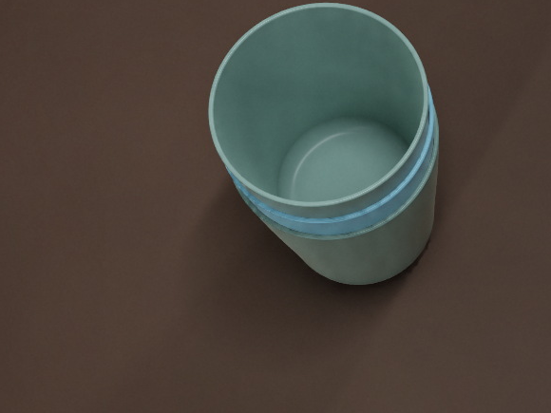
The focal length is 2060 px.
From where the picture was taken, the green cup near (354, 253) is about 74.5 centimeters away.
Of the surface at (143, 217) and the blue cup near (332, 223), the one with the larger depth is the surface at (143, 217).
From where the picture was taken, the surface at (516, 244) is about 80.2 centimeters away.
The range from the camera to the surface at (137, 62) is 85.9 centimeters.
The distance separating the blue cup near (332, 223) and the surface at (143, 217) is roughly 14.1 centimeters.
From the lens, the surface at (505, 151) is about 81.7 centimeters away.
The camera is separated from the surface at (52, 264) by 83.2 centimeters.
